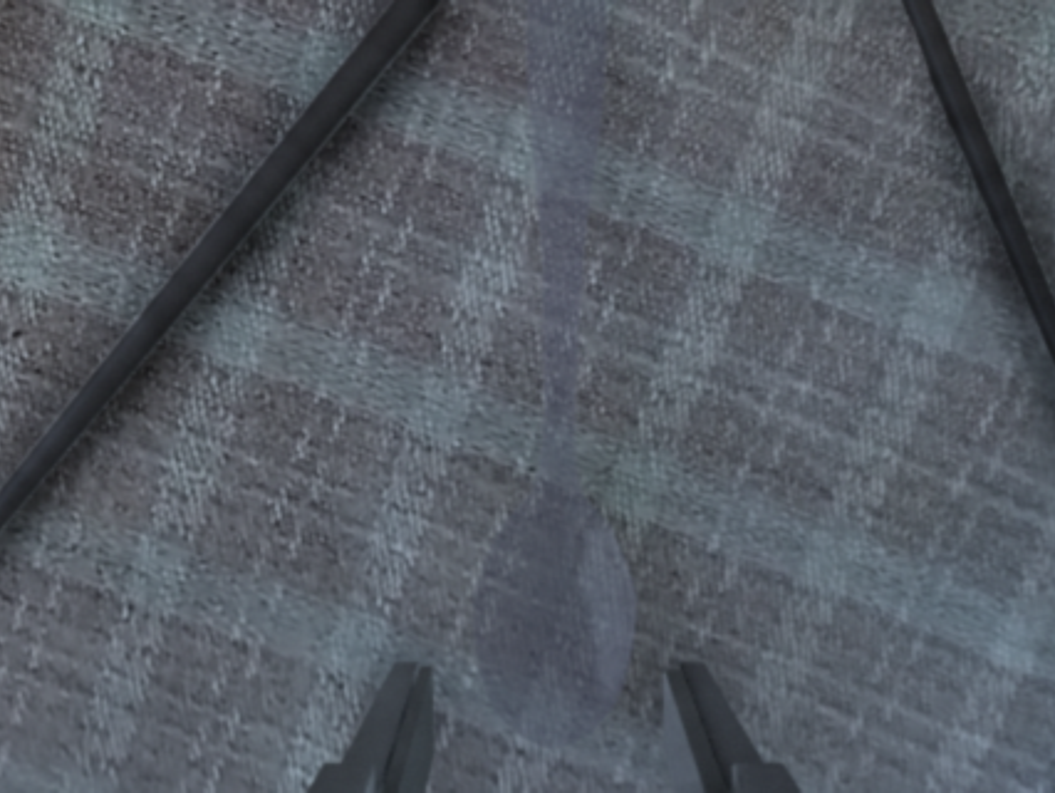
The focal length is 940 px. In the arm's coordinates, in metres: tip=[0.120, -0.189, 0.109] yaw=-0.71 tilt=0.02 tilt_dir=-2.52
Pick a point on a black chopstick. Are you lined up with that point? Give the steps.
Black chopstick: pixel (947, 70)
Spot straight below the gripper: (548, 673)
Error right in the image ≈ 0.068 m
Error up in the image ≈ 0.108 m
Image right, in the arm's axes = (cos(yaw), sin(yaw)) = (cos(-0.71), sin(-0.71)) = (0.758, -0.652)
Image up, in the arm's axes = (-sin(yaw), cos(yaw)) = (0.652, 0.758)
Move = error right × image right + error up × image up = 0.068 × (0.758, -0.652) + 0.108 × (0.652, 0.758) = (0.122, 0.038) m
Goal = tip + move = (0.120, -0.189) + (0.122, 0.038) = (0.242, -0.151) m
Distance to move = √(0.122² + 0.038²) = 0.128 m
Lined up (within 0.02 m)? 0.128 ≥ 0.02, so no
